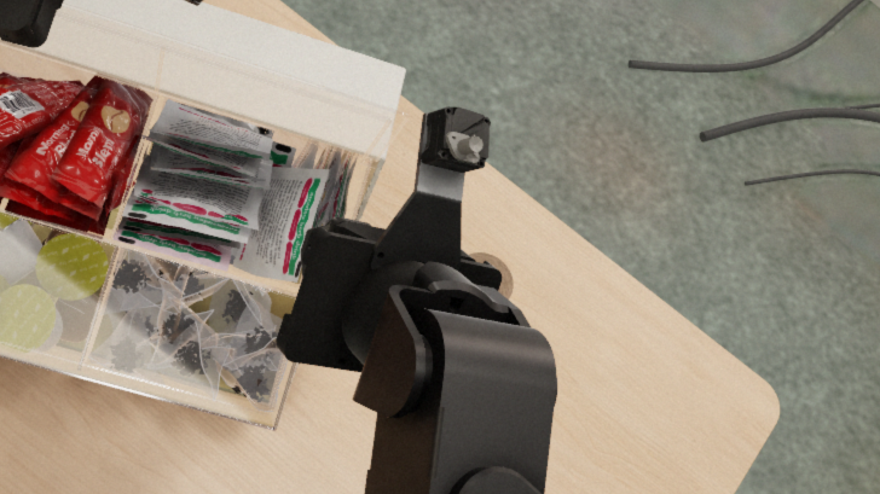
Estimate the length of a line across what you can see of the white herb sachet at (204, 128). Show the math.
Actual size ≈ 6.9 cm
Edge pixels: (159, 115), (270, 149)
Apparent size = √((270 - 159)² + (149 - 115)²) = 116 px
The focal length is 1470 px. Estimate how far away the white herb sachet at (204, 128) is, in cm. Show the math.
Distance from the camera = focal length · actual size / apparent size = 1470 · 6.9 / 116 = 87.4 cm
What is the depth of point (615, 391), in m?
1.122
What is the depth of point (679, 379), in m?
1.144
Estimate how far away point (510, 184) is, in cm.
117.3
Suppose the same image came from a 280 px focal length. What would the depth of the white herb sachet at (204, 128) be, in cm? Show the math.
Distance from the camera = focal length · actual size / apparent size = 280 · 6.9 / 116 = 16.7 cm
